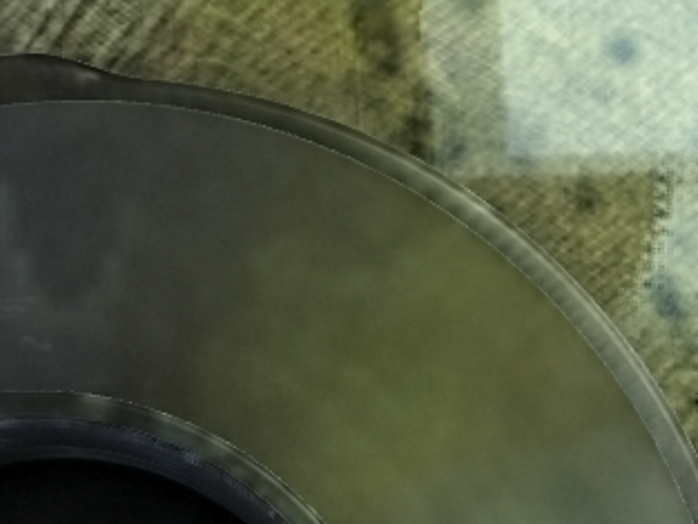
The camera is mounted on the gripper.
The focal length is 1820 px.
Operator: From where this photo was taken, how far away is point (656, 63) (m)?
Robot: Around 0.229 m.
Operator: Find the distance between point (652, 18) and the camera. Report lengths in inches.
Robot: Approximately 9.1 in.
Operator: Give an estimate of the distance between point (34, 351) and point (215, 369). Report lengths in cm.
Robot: Best guess: 1.5 cm.
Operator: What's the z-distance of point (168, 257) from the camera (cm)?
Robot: 15.9 cm or so.
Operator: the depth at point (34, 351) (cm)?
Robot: It's about 14.6 cm away.
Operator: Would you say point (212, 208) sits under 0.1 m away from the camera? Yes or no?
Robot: no
